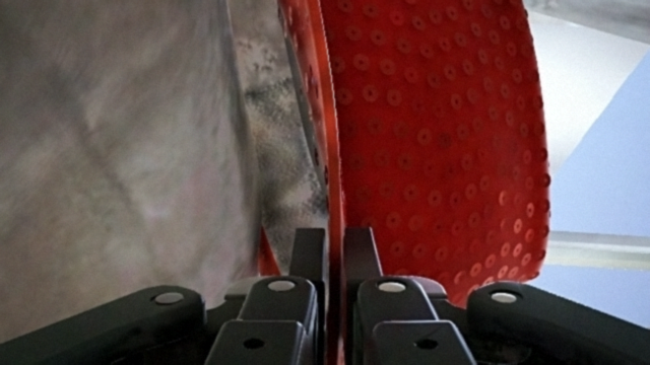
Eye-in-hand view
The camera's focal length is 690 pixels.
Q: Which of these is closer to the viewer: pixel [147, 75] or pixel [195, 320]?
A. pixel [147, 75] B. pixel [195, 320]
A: B.
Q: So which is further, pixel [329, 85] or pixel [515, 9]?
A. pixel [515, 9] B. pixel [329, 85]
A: A.
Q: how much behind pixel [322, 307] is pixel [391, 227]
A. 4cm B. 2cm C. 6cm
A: C.
